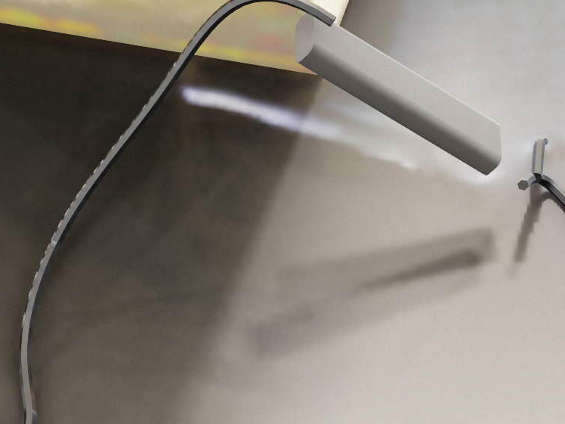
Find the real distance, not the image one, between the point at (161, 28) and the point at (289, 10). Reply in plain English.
Looks like 3 cm.
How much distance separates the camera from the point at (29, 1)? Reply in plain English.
I'd estimate 59 cm.
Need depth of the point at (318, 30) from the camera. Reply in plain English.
I'd say 53 cm.
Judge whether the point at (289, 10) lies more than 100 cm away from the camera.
Nope
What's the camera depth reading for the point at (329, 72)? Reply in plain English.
Approximately 53 cm.
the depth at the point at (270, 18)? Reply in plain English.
I'd estimate 58 cm.
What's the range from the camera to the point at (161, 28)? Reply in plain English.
About 59 cm from the camera.
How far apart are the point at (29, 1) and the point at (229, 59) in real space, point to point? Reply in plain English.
I'd say 4 cm.
